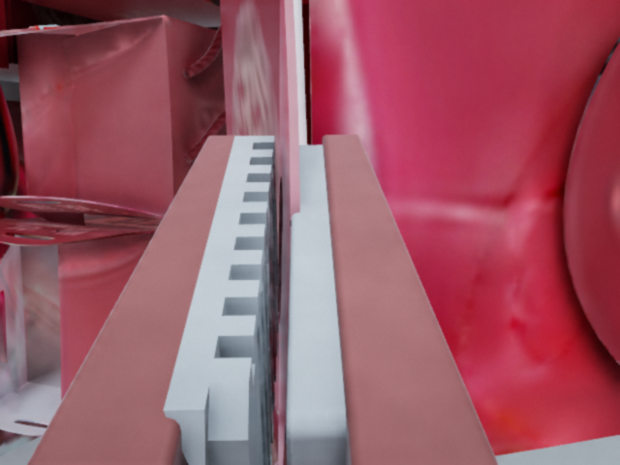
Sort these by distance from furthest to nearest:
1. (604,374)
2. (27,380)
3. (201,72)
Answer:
(27,380) > (201,72) > (604,374)

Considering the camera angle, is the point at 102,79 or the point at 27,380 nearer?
the point at 102,79

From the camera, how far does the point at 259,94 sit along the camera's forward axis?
128 millimetres

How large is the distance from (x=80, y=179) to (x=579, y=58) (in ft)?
0.838

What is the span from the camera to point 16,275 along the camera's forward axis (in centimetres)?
33.9

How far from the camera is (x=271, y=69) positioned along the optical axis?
0.114 metres

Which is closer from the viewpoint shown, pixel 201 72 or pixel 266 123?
pixel 266 123

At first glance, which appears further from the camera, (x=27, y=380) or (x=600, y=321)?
(x=27, y=380)

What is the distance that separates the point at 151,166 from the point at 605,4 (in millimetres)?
232

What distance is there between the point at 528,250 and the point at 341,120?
1.50 inches

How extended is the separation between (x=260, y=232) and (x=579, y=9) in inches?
3.17

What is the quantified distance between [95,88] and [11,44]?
6.8 centimetres

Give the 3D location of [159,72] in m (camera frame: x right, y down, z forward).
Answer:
(-0.067, -0.071, 0.299)

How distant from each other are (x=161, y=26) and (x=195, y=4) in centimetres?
4.2

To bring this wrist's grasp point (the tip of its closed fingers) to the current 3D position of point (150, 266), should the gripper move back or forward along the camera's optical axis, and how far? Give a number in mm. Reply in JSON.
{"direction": "back", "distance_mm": 28}

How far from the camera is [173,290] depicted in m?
0.043

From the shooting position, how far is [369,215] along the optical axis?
0.052 m

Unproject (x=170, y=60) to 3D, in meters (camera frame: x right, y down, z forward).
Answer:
(-0.062, -0.077, 0.300)

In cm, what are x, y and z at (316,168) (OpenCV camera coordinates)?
(0.1, -0.6, 6.3)

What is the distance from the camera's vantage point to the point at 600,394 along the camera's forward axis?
119 millimetres

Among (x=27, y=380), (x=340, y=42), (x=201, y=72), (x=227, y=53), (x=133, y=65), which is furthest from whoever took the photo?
(x=27, y=380)

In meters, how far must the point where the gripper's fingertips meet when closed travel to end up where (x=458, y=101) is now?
0.042

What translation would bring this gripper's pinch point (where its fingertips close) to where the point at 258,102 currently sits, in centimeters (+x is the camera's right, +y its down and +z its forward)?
(-0.7, -2.4, 5.7)

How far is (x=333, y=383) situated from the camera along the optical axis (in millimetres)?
36

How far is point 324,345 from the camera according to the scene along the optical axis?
3.8 centimetres

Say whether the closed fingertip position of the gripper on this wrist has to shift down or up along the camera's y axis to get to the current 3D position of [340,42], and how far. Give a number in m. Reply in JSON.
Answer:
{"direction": "up", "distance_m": 0.026}

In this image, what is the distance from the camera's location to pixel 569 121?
0.352 feet
